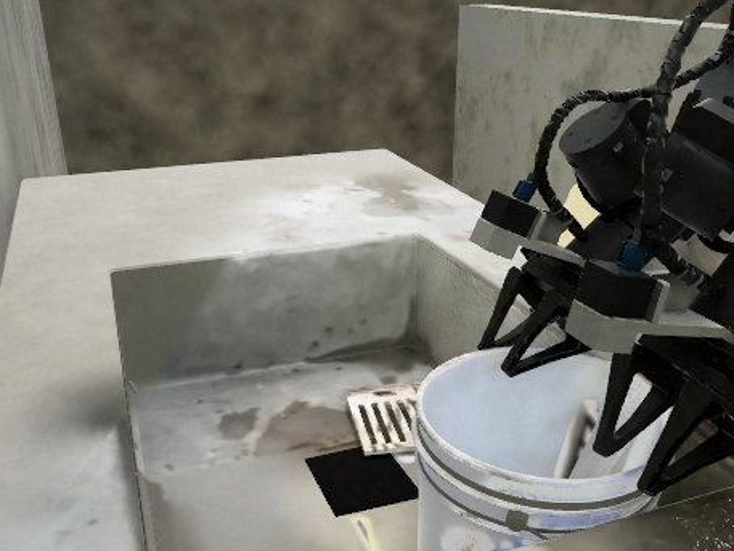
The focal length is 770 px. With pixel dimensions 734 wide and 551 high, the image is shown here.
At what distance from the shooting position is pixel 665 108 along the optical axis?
1.312ft

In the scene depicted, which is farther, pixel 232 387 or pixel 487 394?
pixel 232 387

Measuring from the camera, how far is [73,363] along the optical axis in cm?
66.6

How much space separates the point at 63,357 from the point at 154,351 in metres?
0.25

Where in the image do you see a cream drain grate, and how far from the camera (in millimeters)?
[367, 400], 884 millimeters

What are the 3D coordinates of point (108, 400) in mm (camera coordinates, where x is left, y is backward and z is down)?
(206, -608, 100)

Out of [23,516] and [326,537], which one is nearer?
[23,516]

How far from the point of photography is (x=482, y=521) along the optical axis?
1.683 feet

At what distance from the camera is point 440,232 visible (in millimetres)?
1000

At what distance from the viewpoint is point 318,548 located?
0.68 meters

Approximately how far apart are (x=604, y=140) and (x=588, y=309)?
7.98 inches

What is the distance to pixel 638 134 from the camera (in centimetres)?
60.2

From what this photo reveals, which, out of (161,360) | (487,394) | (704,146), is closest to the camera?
(704,146)

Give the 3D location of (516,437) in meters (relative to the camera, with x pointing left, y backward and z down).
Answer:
(-0.131, -0.678, 0.143)

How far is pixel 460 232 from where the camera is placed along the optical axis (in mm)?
1000

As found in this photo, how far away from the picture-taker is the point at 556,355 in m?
0.64

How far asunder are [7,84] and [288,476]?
2.942ft

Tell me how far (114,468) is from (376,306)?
20.90 inches
